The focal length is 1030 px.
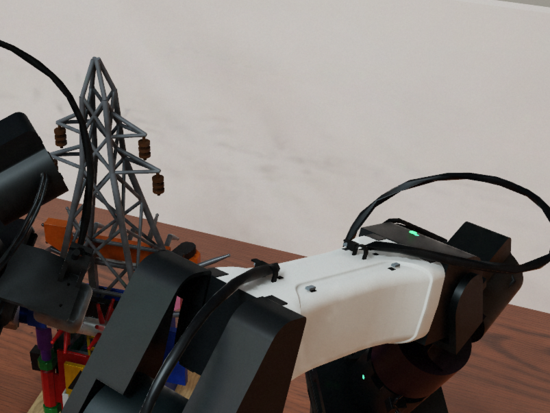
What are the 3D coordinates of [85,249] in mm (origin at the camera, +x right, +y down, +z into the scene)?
(-158, 36, 850)

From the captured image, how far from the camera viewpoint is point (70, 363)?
100.7 centimetres

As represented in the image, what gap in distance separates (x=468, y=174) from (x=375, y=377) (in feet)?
0.556

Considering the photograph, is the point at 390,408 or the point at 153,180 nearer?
the point at 390,408

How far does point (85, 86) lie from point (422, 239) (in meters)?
0.370

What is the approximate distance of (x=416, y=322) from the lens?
0.645 m

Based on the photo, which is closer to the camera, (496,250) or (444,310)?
(444,310)

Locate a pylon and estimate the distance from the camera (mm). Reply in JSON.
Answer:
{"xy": [126, 169], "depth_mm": 978}

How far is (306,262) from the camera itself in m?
0.588

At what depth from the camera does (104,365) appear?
1.687 feet

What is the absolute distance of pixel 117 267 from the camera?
42.31 inches

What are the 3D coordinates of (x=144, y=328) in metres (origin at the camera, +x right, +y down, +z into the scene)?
(-0.065, 0.061, 0.511)

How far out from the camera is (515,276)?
77.9 centimetres

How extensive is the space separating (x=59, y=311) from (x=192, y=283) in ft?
1.124

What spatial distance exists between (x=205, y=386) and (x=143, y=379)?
2.15 inches

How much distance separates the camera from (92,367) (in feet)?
1.695

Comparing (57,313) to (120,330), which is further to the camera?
(57,313)

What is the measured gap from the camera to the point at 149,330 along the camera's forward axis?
510 millimetres
